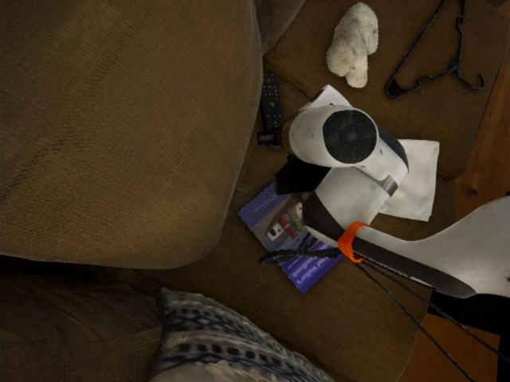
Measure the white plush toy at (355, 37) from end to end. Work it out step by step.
True size ≈ 16.7 cm
Endpoints: (344, 75), (366, 4)
Apparent size = √((366 - 344)² + (75 - 4)²) = 74 px
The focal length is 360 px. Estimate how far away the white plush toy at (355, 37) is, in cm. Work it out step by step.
Depth = focal length · true size / apparent size = 360 · 16.7 / 74 = 81.2 cm
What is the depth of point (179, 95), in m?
0.40
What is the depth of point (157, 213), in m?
0.42
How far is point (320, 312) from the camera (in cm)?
78.5
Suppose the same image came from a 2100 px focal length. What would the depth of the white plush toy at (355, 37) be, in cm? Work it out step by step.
Depth = focal length · true size / apparent size = 2100 · 16.7 / 74 = 473.9 cm
